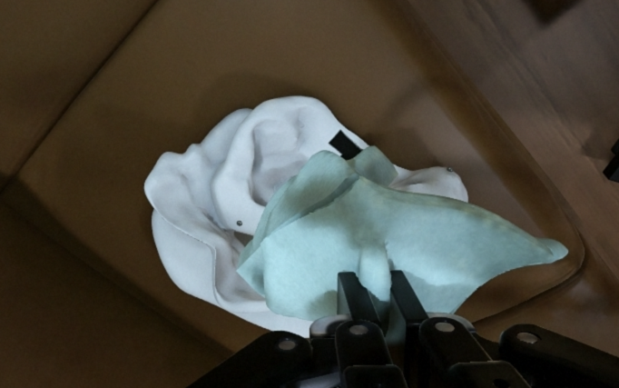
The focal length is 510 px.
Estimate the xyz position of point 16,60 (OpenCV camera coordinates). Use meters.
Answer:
(-0.310, -0.140, 0.543)

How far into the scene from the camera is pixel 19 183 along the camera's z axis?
658 millimetres

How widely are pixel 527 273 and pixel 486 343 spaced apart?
1.894 feet

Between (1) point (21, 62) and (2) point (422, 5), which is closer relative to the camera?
(1) point (21, 62)

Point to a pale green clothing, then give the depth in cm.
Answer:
(382, 238), 16.0 cm

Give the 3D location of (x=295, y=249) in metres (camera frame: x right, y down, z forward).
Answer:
(-0.005, 0.020, 0.185)

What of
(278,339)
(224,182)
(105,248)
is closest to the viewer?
(278,339)

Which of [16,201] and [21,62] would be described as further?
[16,201]

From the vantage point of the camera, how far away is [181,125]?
0.568 meters

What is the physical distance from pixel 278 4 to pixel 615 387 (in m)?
0.452

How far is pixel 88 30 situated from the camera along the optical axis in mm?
525

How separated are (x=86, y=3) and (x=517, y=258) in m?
0.484

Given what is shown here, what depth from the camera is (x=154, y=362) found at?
708mm

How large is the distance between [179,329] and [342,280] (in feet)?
2.190

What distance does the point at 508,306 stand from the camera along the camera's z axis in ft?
2.297

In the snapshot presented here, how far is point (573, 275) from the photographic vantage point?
2.215ft

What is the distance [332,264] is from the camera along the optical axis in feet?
0.571

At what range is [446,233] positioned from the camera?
17.3cm
